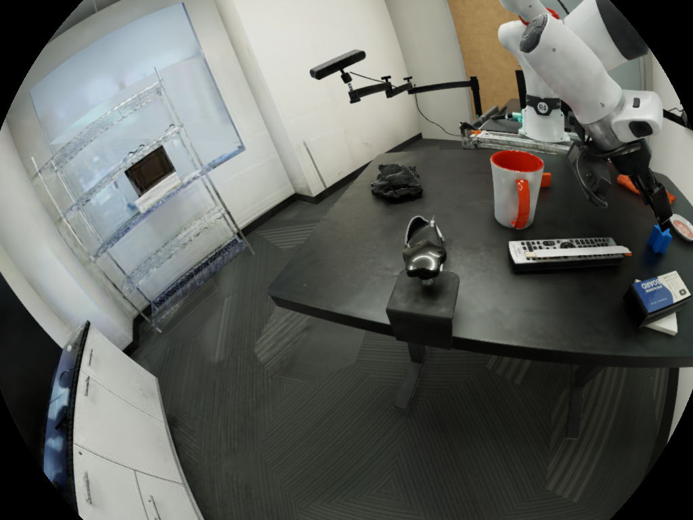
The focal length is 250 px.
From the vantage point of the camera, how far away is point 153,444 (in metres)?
0.83

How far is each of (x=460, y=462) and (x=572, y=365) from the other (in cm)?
61.5

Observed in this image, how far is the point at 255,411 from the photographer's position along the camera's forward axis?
3.602 ft

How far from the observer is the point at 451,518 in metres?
0.52

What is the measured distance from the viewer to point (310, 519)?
63.3 centimetres

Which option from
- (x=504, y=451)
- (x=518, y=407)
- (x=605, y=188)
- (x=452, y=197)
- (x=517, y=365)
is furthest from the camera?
(x=517, y=365)

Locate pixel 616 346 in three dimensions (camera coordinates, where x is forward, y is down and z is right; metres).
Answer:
(0.167, 0.103, 0.324)

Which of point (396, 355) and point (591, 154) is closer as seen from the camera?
point (591, 154)

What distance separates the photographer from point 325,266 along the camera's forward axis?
44.1 cm

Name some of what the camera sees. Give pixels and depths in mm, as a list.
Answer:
- black cloth bag (395, 175): 535 mm
- whiteboard eraser box (630, 300): 175 mm
- long white strip (545, 254): 274 mm

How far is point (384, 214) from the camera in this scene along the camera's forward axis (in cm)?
50.8

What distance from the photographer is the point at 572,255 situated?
9.96 inches

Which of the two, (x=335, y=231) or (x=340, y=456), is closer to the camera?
(x=335, y=231)

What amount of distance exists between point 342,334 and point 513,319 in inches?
45.21

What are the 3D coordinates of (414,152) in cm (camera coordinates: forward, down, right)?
(71.8, -33.0, 20.9)

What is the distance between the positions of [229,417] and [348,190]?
1.29 metres

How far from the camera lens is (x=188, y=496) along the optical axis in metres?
0.70

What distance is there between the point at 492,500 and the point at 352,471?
0.57m
